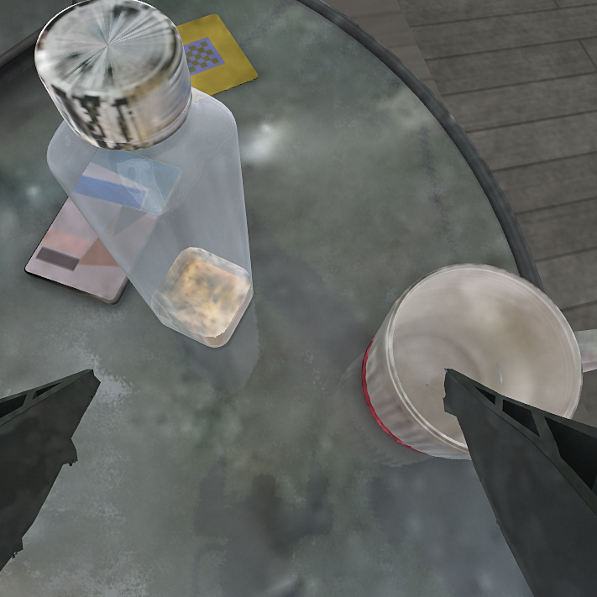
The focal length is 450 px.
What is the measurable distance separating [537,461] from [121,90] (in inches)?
4.62

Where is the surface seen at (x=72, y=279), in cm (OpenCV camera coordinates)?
(-14.3, -1.2, 28.9)

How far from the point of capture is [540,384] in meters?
0.226

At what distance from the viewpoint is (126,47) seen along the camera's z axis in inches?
4.60

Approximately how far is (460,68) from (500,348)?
139.4 cm

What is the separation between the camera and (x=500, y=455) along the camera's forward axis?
78mm

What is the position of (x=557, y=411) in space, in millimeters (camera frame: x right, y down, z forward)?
(116, 51, 204)

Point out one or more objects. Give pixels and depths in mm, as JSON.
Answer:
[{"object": "clear bottle", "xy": [159, 240], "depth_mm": 152}, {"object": "silver bottle cap", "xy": [150, 81], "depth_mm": 113}]

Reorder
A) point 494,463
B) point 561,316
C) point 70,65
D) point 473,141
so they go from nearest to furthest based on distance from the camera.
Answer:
1. point 494,463
2. point 70,65
3. point 561,316
4. point 473,141

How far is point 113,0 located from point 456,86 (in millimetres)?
1452

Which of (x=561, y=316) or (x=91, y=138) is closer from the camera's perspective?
(x=91, y=138)

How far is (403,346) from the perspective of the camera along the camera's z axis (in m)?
0.280

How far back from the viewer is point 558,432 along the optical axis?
76 mm

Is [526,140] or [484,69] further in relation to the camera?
[484,69]

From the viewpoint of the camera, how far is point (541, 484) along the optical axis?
6.6 cm

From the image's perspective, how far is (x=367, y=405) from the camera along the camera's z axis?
0.275 meters

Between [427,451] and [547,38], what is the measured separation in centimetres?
171.0

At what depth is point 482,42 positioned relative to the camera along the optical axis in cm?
143.8
